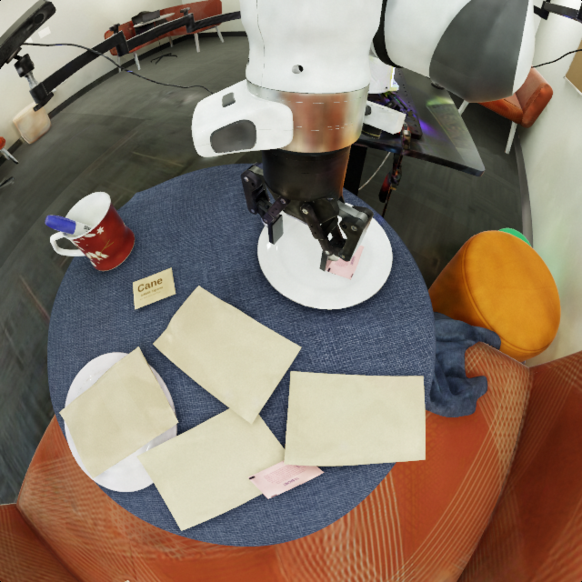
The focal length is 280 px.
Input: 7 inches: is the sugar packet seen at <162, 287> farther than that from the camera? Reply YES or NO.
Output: YES
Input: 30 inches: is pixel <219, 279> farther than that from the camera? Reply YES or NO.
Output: NO
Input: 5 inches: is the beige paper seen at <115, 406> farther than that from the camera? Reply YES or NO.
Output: YES
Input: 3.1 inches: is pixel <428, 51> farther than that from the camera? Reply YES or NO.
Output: YES
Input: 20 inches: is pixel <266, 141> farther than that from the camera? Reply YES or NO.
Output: NO
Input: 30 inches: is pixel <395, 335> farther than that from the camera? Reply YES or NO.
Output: NO
